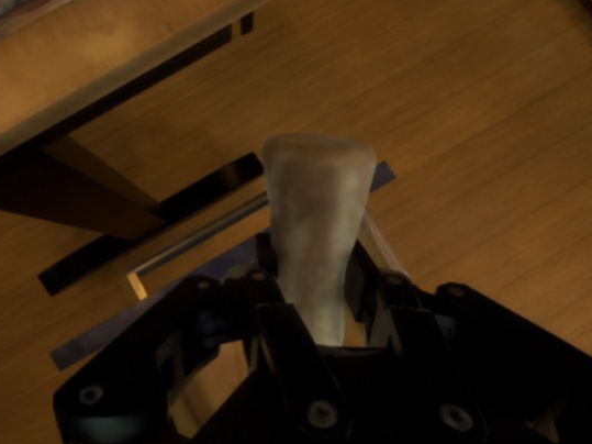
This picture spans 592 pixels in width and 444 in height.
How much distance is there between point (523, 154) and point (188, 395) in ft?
3.792

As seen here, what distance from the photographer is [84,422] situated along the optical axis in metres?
0.063

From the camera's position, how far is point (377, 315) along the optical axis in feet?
0.387

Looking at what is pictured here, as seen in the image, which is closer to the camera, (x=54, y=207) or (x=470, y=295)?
(x=470, y=295)

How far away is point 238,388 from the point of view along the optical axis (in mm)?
84

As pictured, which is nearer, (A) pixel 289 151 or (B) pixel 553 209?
(A) pixel 289 151

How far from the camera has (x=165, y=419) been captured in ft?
0.228

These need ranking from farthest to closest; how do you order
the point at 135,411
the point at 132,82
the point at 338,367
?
the point at 132,82 > the point at 338,367 > the point at 135,411

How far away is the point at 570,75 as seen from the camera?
119.6cm

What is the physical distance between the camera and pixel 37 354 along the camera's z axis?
0.877 m

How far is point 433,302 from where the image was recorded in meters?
0.126

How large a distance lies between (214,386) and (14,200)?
0.961 feet

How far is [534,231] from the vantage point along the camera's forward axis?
43.81 inches

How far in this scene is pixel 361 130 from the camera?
3.572 ft

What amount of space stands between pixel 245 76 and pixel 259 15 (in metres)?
0.198

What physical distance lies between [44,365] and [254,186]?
772 mm

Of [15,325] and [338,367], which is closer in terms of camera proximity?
[338,367]

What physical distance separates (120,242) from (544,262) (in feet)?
3.795

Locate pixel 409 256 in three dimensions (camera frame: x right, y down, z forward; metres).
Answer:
(0.310, 0.101, 1.054)

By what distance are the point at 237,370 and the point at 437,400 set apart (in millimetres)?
345

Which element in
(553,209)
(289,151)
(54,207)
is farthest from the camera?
(553,209)

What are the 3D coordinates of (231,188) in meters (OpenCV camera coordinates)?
(-0.164, -0.080, 0.847)

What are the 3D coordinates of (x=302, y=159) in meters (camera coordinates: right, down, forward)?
(0.001, -0.020, 0.118)
